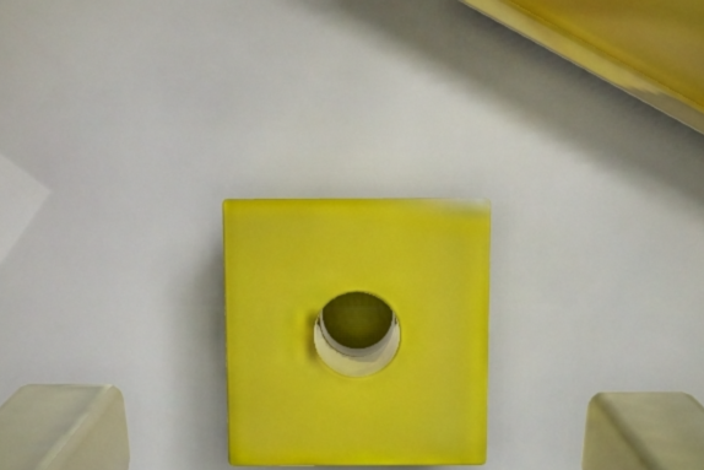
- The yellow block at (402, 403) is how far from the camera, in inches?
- Estimated at 5.3 in.
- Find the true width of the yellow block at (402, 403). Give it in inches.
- I'd put it at 1.9 in.
